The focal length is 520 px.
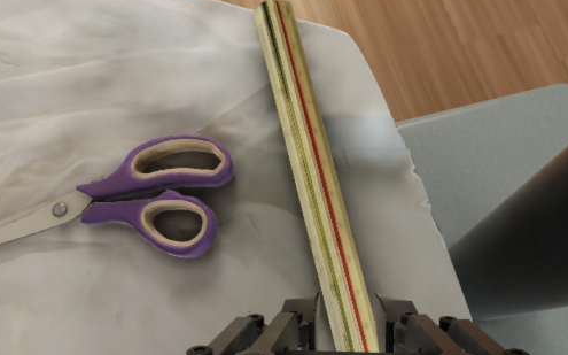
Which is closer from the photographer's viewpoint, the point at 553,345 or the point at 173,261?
the point at 173,261

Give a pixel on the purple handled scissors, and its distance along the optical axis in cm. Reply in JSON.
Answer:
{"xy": [74, 203], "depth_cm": 33.4}

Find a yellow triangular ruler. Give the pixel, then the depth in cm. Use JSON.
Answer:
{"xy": [302, 130], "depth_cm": 30.5}

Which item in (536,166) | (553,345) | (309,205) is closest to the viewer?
(309,205)

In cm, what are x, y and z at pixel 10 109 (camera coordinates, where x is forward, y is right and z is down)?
(36.7, -17.8, -4.4)

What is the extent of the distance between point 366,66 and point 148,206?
162 millimetres

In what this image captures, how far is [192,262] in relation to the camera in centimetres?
32.4

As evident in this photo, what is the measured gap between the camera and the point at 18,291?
0.329m

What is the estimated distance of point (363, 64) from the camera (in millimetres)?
337

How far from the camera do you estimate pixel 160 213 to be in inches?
13.25

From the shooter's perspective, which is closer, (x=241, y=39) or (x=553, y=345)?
(x=241, y=39)

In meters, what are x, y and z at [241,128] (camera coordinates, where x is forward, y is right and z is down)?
(0.342, -0.027, -0.031)

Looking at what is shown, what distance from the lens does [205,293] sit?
31.8 cm

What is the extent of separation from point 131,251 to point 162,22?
153 millimetres

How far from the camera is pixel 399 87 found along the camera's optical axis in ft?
3.762

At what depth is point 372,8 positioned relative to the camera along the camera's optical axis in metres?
1.217

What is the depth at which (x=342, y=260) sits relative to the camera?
0.972 ft

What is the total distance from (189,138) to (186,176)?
0.082 ft

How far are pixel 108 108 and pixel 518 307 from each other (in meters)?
0.452
